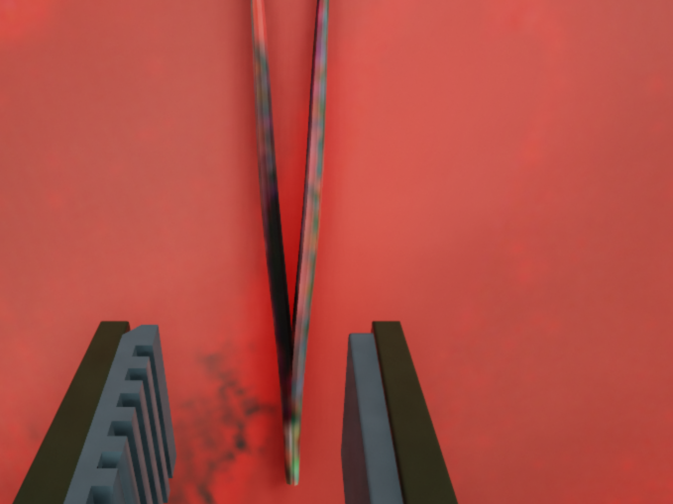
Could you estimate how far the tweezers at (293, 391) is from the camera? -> 0.123 meters
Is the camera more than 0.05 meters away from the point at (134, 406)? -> yes
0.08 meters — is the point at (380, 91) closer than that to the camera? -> no
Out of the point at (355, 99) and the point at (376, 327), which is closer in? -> the point at (376, 327)
